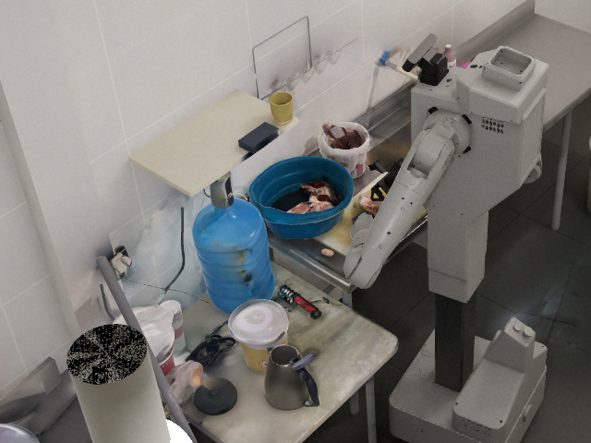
Prompt: Is the blue water jug at pixel column 232, row 243 more than 200 centimeters from where the picture was taken?
Response: yes

Prompt: Find the distance between the steel kettle at pixel column 279, row 389 and the camera.
Response: 347 centimeters

Prompt: how much behind the yellow cup at pixel column 281, row 114 is the blue bowl at pixel column 281, row 177
Response: 59 centimeters

Prompt: The surface at column 589, row 349 closer than 200 centimeters to the lens?
Response: no

Prompt: What's the distance to the surface at column 136, row 309 from the camera position?
Response: 364 centimeters

